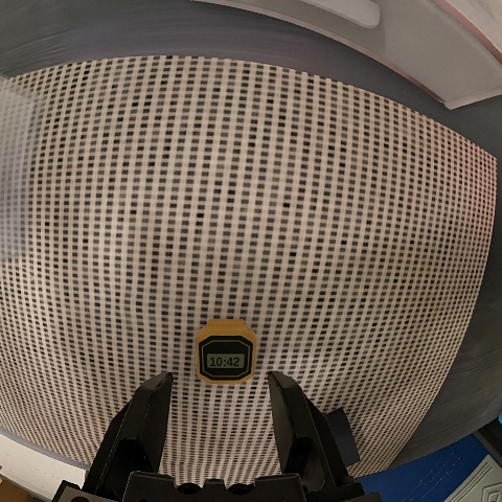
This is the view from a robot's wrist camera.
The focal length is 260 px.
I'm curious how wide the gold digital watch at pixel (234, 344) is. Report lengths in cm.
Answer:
roughly 3.1 cm
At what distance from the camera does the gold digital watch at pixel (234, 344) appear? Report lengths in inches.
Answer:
roughly 4.9 in
